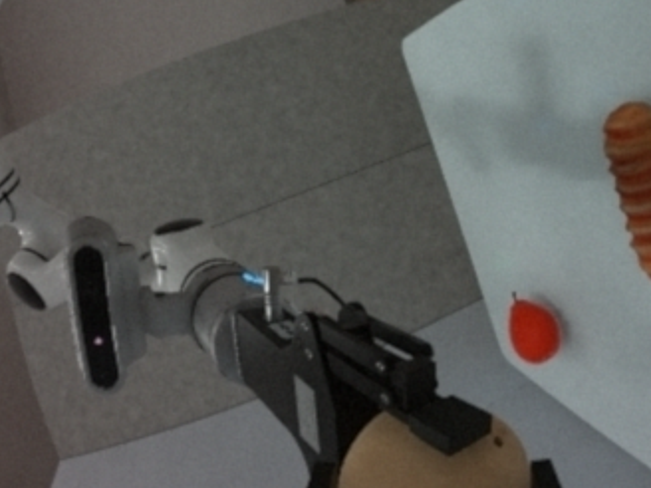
The depth of the spot at [264, 260] is 1.067 m.
Between the spot at [538, 84] and the spot at [272, 131], the one that comes first in depth is the spot at [538, 84].
The estimated distance from the spot at [461, 211] to the spot at [538, 84] is 0.354 m.
Along the camera's viewing axis, the spot at [161, 171] is 1.053 m out.
The spot at [461, 211] appears at a camera distance of 0.717 m.
Weighing the spot at [560, 260] against the spot at [223, 70] for camera distance, the nearer is the spot at [560, 260].
The direct distance between the spot at [223, 70] and the spot at [560, 260] works out to 0.869 m.
